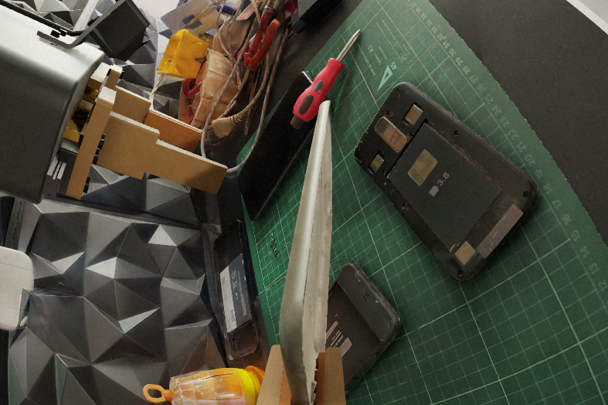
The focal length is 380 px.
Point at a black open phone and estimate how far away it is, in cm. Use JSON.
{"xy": [480, 241], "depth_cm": 20.1}
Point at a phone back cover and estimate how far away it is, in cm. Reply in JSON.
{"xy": [297, 307], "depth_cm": 7.4}
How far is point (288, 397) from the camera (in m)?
0.086
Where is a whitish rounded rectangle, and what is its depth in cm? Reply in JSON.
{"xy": [0, 308], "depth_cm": 23.6}
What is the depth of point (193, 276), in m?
0.422
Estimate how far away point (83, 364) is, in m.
0.269
